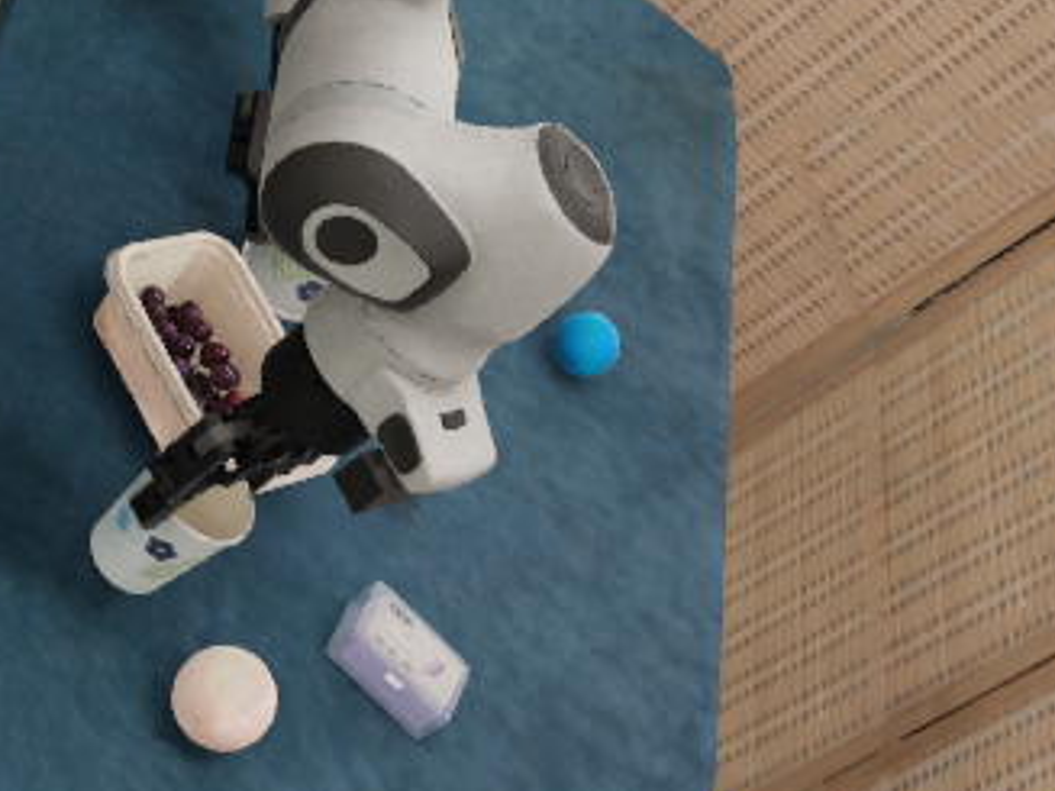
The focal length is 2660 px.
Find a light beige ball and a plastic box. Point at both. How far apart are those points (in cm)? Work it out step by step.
Light beige ball: pixel (221, 711), depth ≈ 156.0 cm
Plastic box: pixel (424, 692), depth ≈ 170.8 cm
Difference across the image ≈ 13.0 cm
Depth difference = 170.8 − 156.0 = 14.8 cm
Total distance = √(difference across the image² + depth difference²) = √(13.0² + 14.8²) = 19.7 cm
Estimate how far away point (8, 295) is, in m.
1.703
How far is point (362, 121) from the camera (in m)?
1.329
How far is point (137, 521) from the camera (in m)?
1.546
